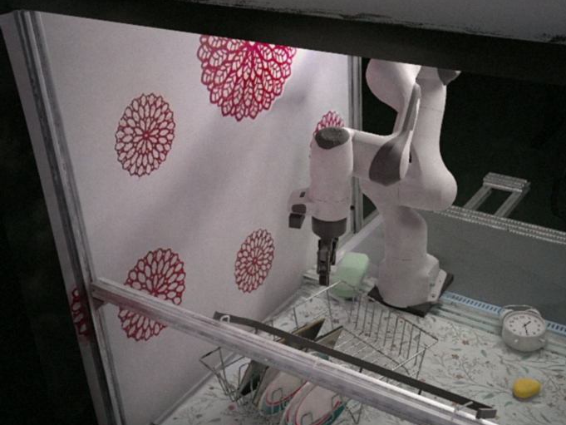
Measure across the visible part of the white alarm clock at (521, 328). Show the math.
Physical size ≈ 10.5 cm
Edge pixels: (503, 328), (546, 328)
Size in pixels = 546 − 503 = 43 px
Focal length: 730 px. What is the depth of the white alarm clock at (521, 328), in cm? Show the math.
Distance = focal length × physical size / size in pixels = 730 × 10.5 / 43 = 178.3 cm
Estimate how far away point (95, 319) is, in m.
1.43
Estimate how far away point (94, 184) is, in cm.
138.9
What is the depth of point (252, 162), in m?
1.82
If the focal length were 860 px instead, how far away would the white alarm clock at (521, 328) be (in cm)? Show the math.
Distance = focal length × physical size / size in pixels = 860 × 10.5 / 43 = 210.0 cm
